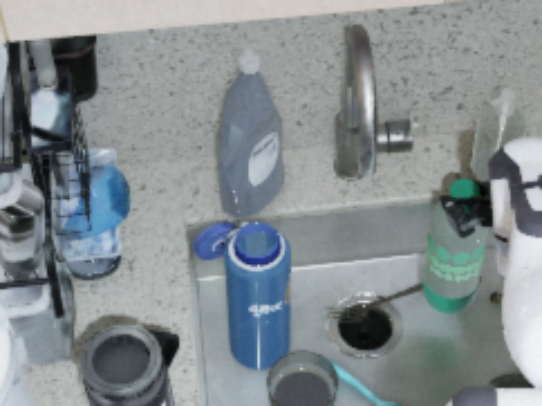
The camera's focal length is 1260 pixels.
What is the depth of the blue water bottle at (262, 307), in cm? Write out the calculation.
Actual size ≈ 21.3 cm
Edge pixels: (232, 222), (280, 356)
Apparent size = √((280 − 232)² + (356 − 222)²) = 142 px
Distance = focal length × actual size / apparent size = 1260 × 21.3 / 142 = 189.0 cm
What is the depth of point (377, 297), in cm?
199.2
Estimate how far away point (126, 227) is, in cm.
186.9
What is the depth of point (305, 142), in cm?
197.1
